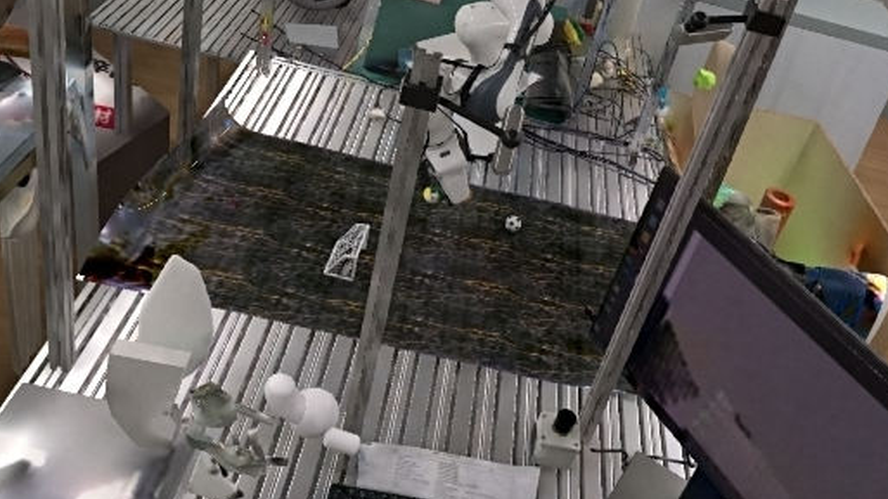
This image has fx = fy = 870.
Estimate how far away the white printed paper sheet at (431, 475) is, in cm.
143.6
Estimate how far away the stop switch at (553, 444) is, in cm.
145.5
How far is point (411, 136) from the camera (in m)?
1.05
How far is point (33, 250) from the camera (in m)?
2.17
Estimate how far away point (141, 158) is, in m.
2.79
